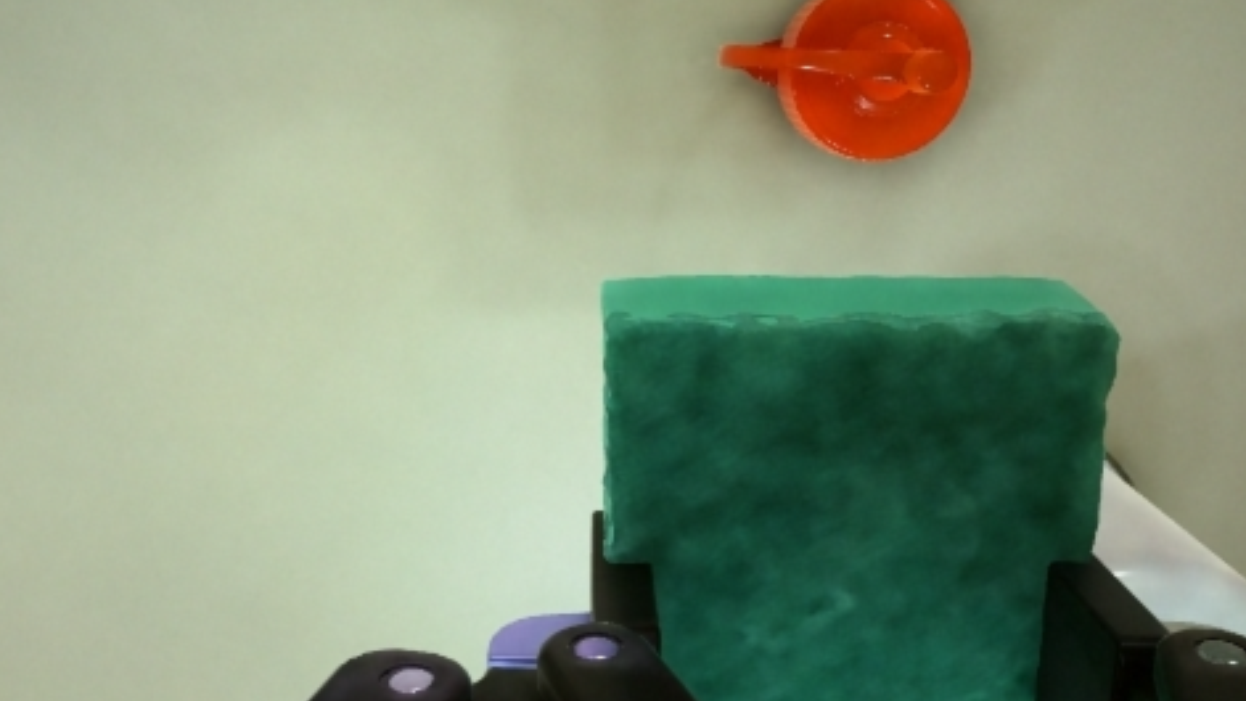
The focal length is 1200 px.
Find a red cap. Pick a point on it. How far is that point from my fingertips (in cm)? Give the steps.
Where the fingertips would meet: pixel (812, 569), depth ≈ 16.9 cm
Red cap: pixel (900, 35), depth ≈ 26.7 cm
Ahead = object depth − fingertip depth = 26.7 − 16.9 = 9.8 cm
Right of the fingertips ≈ 4.1 cm
Down from the fingertips ≈ -9.9 cm
Distance = √(ahead² + right² + down²) = √(9.8² + 4.1² + (-9.9)²) = 14.5 cm
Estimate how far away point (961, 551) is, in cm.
14.5
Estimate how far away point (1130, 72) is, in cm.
28.8
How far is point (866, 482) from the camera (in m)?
0.144
